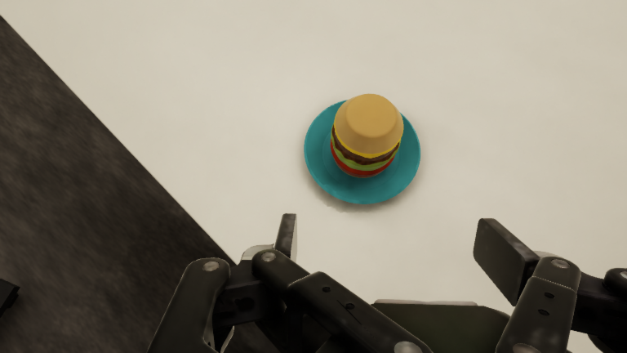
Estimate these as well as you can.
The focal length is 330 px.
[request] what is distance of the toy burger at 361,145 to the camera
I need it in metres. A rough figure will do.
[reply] Estimated at 0.23 m.
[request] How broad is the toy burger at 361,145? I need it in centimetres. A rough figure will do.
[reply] About 5 cm.
